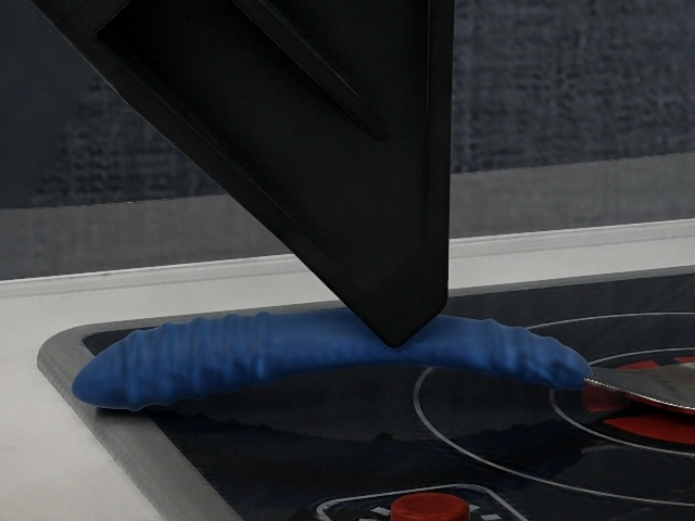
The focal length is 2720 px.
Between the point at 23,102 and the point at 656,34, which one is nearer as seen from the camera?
the point at 23,102

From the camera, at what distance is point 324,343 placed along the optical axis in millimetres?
451

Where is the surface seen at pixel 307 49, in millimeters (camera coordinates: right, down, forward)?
(-6, -33, 425)

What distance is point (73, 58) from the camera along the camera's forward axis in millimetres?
635

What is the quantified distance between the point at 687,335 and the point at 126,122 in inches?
7.27

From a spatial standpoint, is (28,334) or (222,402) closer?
(222,402)

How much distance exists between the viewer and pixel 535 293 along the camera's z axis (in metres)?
0.534

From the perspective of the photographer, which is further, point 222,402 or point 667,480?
point 222,402

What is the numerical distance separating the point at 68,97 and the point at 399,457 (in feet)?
0.725

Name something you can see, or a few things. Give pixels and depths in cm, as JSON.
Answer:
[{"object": "spoon", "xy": [249, 355], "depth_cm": 45.0}]

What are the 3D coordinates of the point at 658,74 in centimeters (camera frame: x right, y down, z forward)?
(7.9, -4.7, 69.0)

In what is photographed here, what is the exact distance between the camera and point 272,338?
0.453 metres

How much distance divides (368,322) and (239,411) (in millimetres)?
31

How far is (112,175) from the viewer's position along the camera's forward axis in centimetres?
64.5

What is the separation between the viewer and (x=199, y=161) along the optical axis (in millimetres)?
427

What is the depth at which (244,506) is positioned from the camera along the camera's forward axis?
1.373 ft

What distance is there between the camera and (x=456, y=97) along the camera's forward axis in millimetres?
672
